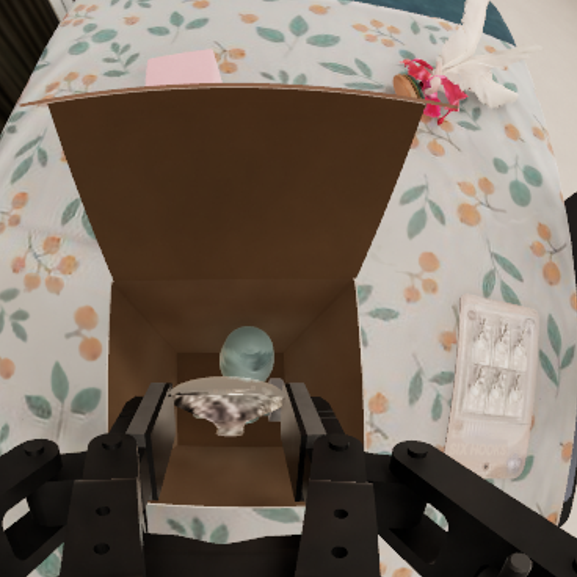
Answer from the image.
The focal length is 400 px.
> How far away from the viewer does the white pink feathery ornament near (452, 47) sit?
~32.1 centimetres
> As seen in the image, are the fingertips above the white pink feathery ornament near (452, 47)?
no
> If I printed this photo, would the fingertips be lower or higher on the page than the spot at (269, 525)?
higher
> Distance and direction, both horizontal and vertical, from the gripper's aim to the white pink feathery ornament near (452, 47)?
right by 24.2 centimetres / up by 27.3 centimetres
